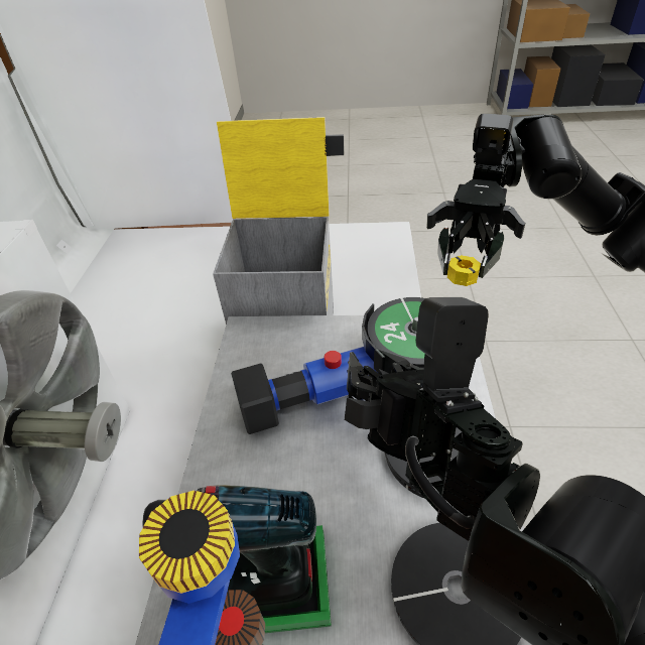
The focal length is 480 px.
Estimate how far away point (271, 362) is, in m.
0.775
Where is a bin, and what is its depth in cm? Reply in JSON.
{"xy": [276, 158], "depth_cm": 88.4}
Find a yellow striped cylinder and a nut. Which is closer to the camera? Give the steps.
Yellow striped cylinder: pixel (176, 545), depth ≈ 24.6 cm
Nut: pixel (461, 266), depth ≈ 70.2 cm
Comparison: 24.6 < 70.2
Closer: yellow striped cylinder
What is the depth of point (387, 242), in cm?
127.5
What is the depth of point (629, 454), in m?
1.683
